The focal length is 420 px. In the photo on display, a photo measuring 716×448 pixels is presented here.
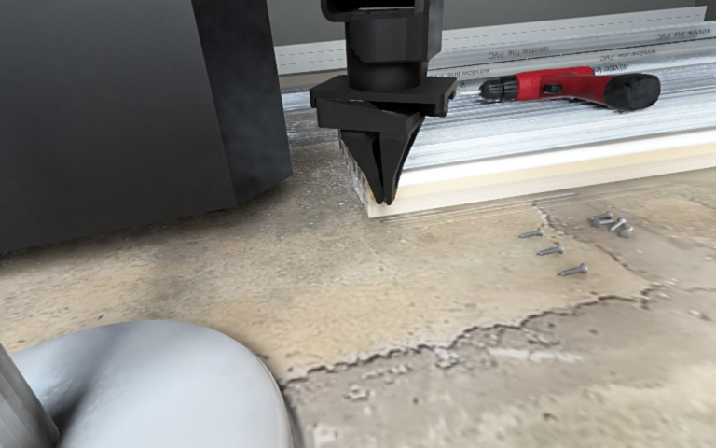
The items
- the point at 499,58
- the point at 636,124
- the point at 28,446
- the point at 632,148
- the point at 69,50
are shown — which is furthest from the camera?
the point at 499,58

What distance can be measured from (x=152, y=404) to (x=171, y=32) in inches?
9.75

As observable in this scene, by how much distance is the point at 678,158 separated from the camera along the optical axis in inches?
17.36

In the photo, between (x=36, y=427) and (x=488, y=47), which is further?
(x=488, y=47)

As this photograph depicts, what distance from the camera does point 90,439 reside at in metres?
0.167

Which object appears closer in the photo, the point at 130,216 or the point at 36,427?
the point at 36,427

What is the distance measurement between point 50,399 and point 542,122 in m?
0.541

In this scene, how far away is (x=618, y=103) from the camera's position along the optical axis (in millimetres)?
518

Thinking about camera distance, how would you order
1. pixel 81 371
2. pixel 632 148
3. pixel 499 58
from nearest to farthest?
pixel 81 371 → pixel 632 148 → pixel 499 58

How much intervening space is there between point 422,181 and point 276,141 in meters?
0.145

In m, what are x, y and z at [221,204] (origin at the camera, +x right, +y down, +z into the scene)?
(-0.116, -0.016, 0.353)

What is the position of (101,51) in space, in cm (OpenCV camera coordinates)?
(-17.7, -11.8, 28.7)

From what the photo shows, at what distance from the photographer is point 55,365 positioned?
0.209m

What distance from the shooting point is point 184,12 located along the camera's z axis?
0.295 m

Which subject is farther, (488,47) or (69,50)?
(488,47)

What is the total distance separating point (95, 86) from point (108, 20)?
0.045 meters

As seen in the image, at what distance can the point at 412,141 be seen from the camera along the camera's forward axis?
352mm

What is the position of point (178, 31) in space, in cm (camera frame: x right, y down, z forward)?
(-12.8, -13.7, 29.8)

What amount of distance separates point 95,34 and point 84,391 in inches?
9.09

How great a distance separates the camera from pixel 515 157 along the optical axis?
408 millimetres

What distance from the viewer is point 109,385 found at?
0.630ft

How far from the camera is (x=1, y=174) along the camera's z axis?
0.964 ft

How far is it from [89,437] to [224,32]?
281mm
